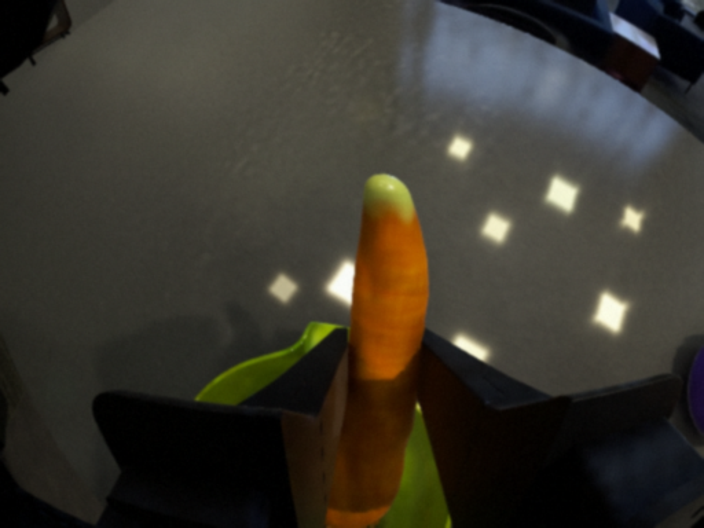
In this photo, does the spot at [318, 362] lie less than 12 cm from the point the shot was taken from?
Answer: Yes
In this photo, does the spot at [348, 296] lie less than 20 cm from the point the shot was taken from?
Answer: No
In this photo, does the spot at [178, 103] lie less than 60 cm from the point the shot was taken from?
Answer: Yes
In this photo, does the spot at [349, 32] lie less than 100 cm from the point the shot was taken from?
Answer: Yes
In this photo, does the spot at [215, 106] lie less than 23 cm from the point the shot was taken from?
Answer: No
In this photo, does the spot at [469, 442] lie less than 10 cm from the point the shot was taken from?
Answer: Yes
